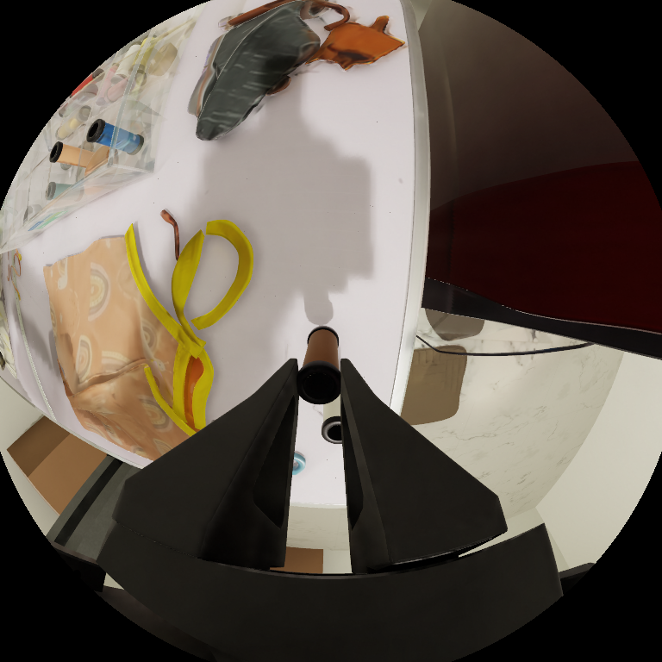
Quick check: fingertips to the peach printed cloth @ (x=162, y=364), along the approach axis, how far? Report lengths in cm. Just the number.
5.4

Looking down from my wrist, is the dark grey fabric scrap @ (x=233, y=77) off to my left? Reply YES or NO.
YES.

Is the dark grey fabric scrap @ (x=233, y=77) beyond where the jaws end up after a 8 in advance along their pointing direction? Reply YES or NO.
NO.

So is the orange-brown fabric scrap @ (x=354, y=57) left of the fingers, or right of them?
right

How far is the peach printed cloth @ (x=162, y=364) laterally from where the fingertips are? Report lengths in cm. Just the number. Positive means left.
13.8

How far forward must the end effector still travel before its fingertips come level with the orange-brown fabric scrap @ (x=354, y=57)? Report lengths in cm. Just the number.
11.1

